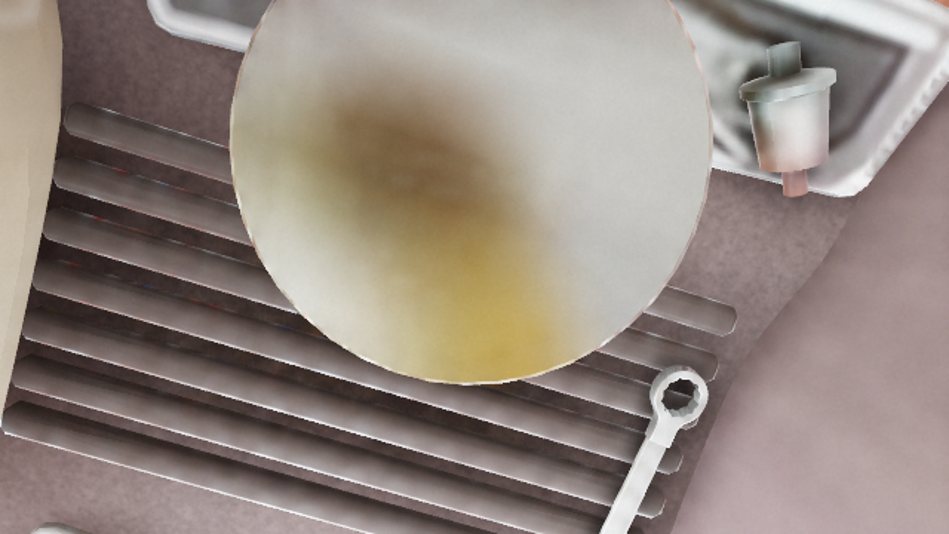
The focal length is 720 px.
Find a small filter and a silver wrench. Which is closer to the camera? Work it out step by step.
Small filter: pixel (799, 146), depth ≈ 23.9 cm
Silver wrench: pixel (659, 427), depth ≈ 27.3 cm
Depths: 23.9 < 27.3
Closer: small filter
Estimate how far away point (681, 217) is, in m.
0.151
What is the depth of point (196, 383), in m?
0.276
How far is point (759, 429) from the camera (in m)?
0.277
